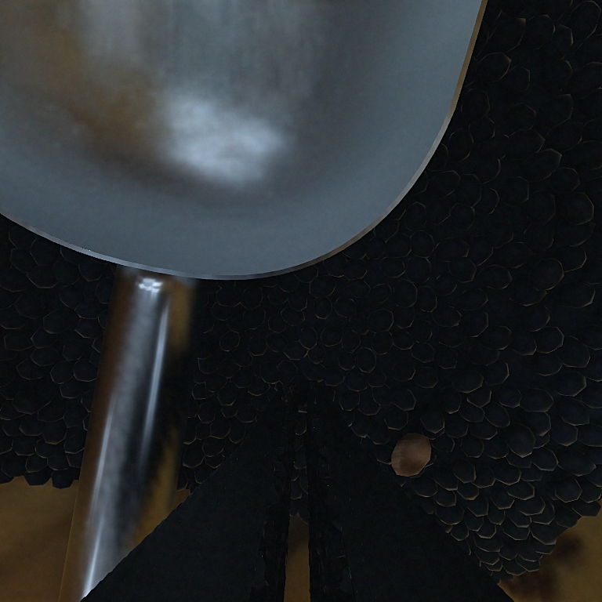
By how much does the camera's distance to the tan oval bean at [405, 455] exceed its distance to the black bean at [579, 208]? In cm, please.
by 2.2 cm
Work out how much farther pixel [30, 499] lies from the camera than pixel [225, 96] does. In cm, please.
About 2.8 cm further away.
What's the 3D distance pixel [30, 499] to the tan oval bean at [405, 455]? In cm, please.
My estimate is 13.9 cm.
